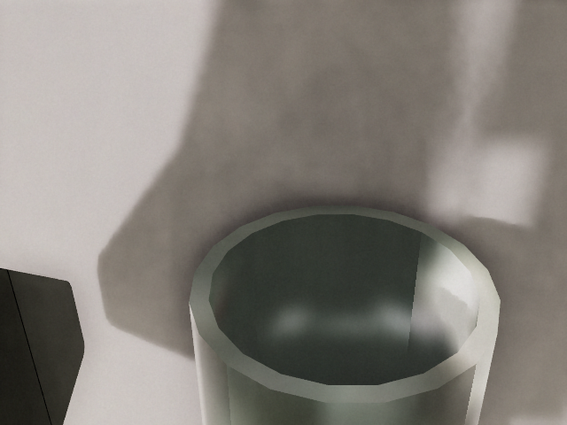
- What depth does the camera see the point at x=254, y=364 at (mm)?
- 62 millimeters.
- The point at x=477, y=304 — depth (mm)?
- 70 millimeters.
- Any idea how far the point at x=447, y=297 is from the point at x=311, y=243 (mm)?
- 18 millimeters.
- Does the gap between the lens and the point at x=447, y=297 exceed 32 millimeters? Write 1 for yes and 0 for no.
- 1
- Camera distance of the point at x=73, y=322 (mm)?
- 84 millimeters.
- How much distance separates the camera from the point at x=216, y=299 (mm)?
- 75 millimeters.
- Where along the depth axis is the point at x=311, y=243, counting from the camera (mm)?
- 85 millimeters.
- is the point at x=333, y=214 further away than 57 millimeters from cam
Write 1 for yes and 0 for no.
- 1
